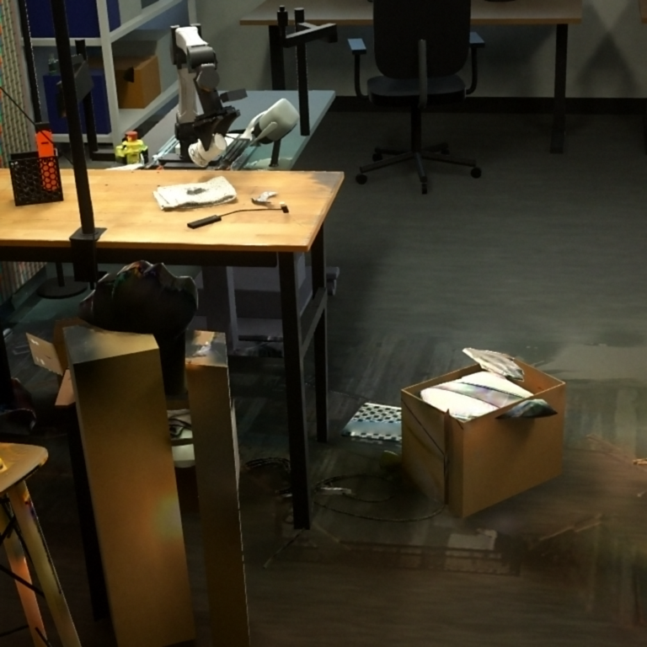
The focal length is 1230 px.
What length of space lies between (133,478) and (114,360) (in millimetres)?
304

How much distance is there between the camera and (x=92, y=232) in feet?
10.55

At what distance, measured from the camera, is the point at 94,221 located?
332.2cm

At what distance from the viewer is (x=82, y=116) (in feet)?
17.62

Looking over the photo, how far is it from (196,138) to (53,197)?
2.089ft

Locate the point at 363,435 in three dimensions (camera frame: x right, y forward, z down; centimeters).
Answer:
(12.8, 393.1, 35.6)

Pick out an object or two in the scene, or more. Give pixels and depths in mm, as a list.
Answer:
- white cloth (168, 196): 3459 mm
- emergency stop button (121, 152): 4040 mm
- black pen holder (29, 172): 3505 mm
- white paper cup (202, 156): 3548 mm

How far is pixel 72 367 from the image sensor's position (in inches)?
106.41

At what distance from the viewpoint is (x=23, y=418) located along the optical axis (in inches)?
157.11

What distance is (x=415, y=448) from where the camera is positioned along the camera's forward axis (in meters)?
3.58

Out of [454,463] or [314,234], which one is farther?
[454,463]

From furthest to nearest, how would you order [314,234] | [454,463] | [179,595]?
[454,463]
[314,234]
[179,595]

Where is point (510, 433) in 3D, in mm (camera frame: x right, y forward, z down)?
(531, 3492, 312)

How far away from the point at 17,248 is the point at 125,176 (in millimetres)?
536

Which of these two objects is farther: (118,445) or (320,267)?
(320,267)

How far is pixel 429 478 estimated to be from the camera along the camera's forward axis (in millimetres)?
3567

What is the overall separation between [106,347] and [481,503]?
1.30 m

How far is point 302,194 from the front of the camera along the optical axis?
136.09 inches
